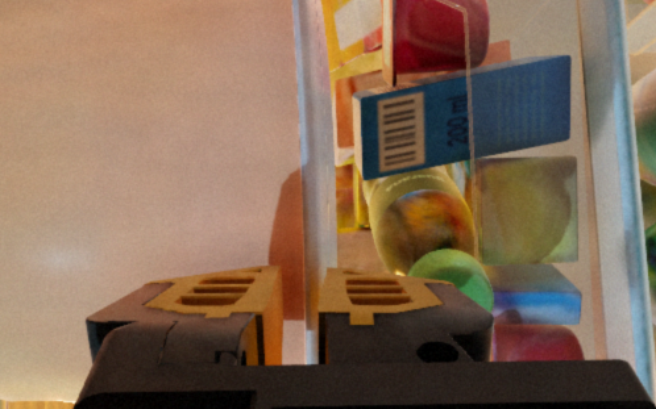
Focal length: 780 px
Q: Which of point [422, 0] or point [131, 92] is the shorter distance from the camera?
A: point [131, 92]
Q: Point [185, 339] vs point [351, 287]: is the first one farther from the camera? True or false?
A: false
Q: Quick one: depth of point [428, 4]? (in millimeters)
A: approximately 323 millimetres
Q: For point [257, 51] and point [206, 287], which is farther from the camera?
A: point [257, 51]
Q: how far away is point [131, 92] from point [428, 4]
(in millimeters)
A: approximately 178 millimetres
